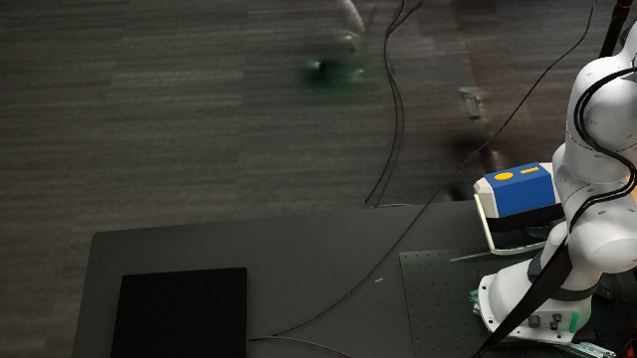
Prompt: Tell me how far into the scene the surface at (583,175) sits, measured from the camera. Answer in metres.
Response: 1.07 metres

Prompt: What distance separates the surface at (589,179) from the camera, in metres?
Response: 1.07 metres

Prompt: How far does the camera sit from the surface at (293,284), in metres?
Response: 1.55 metres

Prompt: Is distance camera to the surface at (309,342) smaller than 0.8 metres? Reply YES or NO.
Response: NO

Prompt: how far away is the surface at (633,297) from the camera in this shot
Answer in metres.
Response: 1.49 metres

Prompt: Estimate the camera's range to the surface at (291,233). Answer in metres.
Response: 1.64 metres

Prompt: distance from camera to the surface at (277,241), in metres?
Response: 1.62 metres

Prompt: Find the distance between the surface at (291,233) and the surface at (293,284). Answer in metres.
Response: 0.14 metres

